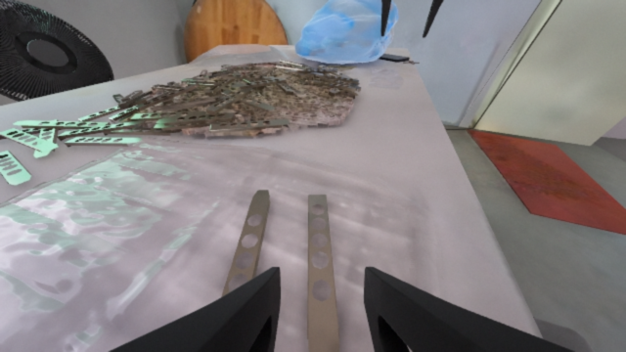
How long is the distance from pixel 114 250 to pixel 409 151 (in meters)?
0.321

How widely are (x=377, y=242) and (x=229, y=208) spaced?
5.21 inches

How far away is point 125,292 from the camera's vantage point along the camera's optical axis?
125 millimetres

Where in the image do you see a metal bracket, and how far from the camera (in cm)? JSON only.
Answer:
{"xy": [318, 315], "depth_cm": 10.7}

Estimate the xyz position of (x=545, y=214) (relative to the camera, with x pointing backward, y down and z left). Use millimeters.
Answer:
(-1138, 230, -1384)

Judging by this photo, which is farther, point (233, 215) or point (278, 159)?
point (278, 159)

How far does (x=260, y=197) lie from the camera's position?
0.178 meters

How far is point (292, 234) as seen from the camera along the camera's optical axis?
0.513 feet

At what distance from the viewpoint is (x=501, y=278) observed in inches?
5.28

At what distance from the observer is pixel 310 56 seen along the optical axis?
0.697 metres

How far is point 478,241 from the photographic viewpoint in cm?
15.7

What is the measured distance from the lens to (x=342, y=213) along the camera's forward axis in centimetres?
17.3

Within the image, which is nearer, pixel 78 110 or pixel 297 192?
pixel 297 192

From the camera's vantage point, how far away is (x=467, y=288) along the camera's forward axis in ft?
0.424

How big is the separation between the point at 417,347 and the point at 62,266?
0.741 feet

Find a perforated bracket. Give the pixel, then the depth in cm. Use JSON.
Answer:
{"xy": [5, 134], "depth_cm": 27.9}

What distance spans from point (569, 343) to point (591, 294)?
517mm

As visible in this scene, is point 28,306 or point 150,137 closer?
point 28,306

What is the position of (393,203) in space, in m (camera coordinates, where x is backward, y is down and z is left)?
(-0.180, 0.026, -0.076)
